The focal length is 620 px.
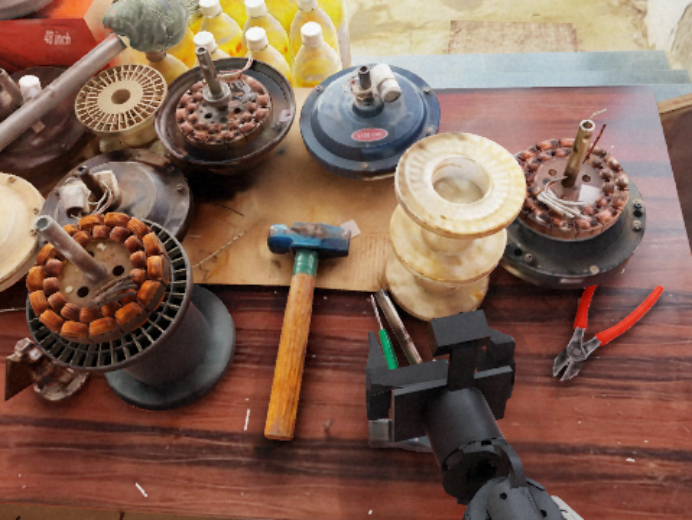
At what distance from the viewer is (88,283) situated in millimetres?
559

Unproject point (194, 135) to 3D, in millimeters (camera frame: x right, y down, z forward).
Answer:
(-189, -155, 772)

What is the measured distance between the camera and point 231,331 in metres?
0.717

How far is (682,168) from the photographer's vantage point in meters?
1.049

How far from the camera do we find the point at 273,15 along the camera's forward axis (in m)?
1.018

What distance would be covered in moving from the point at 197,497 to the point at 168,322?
20.6 cm

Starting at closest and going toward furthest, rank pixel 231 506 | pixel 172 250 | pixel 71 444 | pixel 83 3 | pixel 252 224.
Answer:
pixel 172 250, pixel 231 506, pixel 71 444, pixel 252 224, pixel 83 3

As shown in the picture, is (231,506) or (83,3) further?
(83,3)

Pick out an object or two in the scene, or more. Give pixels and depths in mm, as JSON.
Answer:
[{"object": "cream plastic spool", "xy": [455, 234], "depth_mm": 549}, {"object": "wooden handled hammer", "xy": [285, 390], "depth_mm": 668}, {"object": "blue motor housing", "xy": [412, 106], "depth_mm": 789}, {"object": "copper wound stator", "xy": [67, 315], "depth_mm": 539}]

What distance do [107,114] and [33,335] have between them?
356mm

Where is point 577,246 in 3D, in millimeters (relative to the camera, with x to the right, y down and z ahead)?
(254, -15, 675)

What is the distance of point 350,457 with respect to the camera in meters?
0.651

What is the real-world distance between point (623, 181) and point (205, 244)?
0.500 metres

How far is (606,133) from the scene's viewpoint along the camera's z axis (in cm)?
82.9

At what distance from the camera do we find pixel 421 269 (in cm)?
62.4

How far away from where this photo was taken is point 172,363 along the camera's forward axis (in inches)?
25.65

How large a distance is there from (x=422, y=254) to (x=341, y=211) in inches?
7.60

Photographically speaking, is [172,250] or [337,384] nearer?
[172,250]
